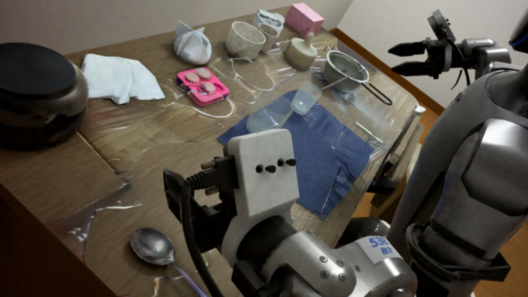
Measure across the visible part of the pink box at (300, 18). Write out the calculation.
Actual size ≈ 11.9 cm
Edges: (289, 9), (317, 31)
Apparent size = √((317 − 289)² + (31 − 9)²) = 36 px
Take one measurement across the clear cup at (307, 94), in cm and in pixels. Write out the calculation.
Actual size ≈ 7.6 cm
Edges: (295, 112), (314, 84)
Apparent size = √((314 − 295)² + (112 − 84)²) = 34 px
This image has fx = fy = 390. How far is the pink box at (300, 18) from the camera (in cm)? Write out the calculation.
Distance = focal length × actual size / apparent size = 390 × 11.9 / 36 = 128.9 cm
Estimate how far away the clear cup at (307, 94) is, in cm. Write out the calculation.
Distance = focal length × actual size / apparent size = 390 × 7.6 / 34 = 87.2 cm
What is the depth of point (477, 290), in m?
1.91
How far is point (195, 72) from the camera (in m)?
0.78
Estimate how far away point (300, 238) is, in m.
0.27
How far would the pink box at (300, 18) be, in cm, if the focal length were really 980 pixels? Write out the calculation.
Distance = focal length × actual size / apparent size = 980 × 11.9 / 36 = 323.9 cm
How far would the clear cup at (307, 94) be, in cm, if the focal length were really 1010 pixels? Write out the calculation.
Distance = focal length × actual size / apparent size = 1010 × 7.6 / 34 = 225.8 cm
